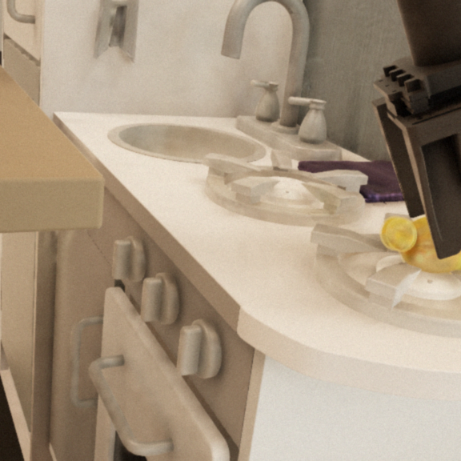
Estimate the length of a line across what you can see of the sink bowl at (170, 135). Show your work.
True span ~ 16.1 cm
Edges: (107, 134), (266, 152)
Span in the image = sqrt((266 - 107)**2 + (152 - 134)**2) = 160 px
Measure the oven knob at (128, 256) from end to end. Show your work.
True span ~ 3.5 cm
Edges: (128, 236), (128, 279)
Span in the image = 279 - 236 = 43 px
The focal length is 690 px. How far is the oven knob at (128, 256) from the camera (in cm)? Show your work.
Distance = focal length * true span / span in the image = 690 * 3.5 / 43 = 56.2 cm
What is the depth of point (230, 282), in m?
0.397
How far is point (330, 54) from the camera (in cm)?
80.8
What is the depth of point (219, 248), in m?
0.445
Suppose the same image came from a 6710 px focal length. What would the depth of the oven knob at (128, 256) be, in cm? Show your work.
Distance = focal length * true span / span in the image = 6710 * 3.5 / 43 = 546.2 cm
